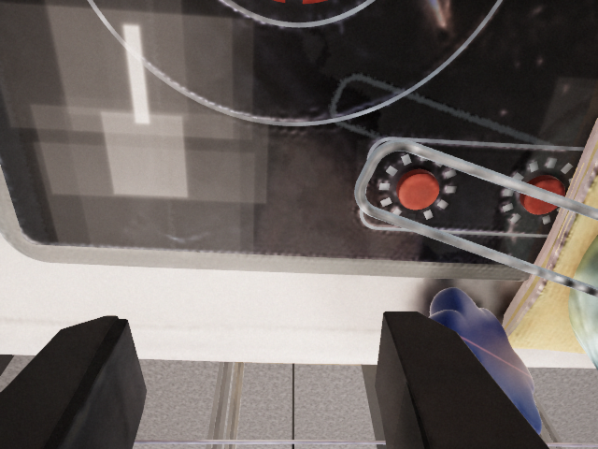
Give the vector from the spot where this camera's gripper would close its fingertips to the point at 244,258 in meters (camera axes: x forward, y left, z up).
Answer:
(0.051, 0.011, 0.016)

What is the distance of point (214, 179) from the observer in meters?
0.123

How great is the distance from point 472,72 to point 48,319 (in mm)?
156

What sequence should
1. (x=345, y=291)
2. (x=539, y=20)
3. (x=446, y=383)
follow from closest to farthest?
(x=446, y=383) → (x=539, y=20) → (x=345, y=291)

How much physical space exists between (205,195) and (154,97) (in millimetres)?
29

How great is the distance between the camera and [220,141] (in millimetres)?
118

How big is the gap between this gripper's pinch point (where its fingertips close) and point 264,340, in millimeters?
78

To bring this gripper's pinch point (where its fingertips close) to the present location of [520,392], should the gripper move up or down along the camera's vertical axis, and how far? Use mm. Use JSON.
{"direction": "down", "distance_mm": 22}

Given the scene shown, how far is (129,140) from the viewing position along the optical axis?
11.7cm

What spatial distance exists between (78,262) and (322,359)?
0.306 feet

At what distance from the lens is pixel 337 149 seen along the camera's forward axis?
0.120 meters

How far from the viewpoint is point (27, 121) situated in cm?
11.3

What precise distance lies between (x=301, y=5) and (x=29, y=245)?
0.105 meters

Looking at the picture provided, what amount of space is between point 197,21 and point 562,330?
0.154 meters

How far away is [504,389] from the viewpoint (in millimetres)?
121

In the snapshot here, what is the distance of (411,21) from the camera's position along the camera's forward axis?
0.340 ft

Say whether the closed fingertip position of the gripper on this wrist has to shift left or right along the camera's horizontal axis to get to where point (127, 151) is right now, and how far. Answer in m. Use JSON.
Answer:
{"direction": "left", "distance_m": 0.040}

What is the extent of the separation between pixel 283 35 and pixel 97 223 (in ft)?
0.249

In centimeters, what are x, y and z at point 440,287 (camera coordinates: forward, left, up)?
(15.1, -4.9, -2.2)

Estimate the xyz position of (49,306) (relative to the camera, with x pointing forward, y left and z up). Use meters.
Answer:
(0.150, 0.086, -0.028)

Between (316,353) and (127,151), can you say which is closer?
(127,151)

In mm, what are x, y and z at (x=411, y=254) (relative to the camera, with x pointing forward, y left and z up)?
(139, -36, -10)

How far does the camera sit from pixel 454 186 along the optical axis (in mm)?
126

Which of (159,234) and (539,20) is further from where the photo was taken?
(159,234)

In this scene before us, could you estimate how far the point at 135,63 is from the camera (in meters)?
0.107

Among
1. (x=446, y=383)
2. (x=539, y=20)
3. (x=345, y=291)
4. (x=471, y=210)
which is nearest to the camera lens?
(x=446, y=383)

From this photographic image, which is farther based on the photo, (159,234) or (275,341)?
(275,341)
